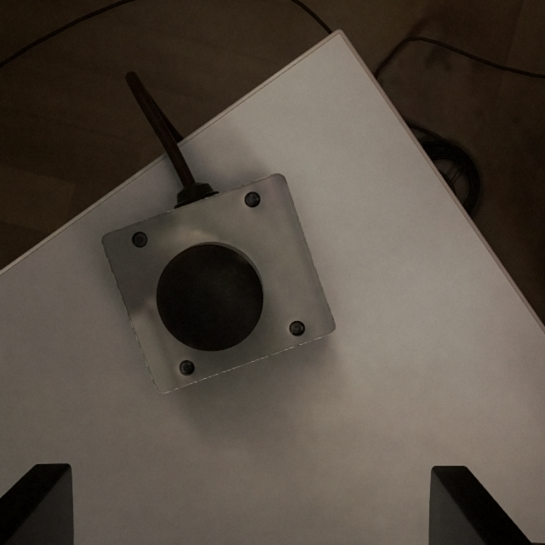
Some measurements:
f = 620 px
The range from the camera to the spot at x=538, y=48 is one hundred three centimetres.
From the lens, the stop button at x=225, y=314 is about twenty-one centimetres away.
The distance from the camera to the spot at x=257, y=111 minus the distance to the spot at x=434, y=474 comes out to nineteen centimetres.
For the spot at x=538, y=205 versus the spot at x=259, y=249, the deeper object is the spot at x=538, y=205.
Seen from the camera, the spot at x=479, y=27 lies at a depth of one hundred three centimetres.
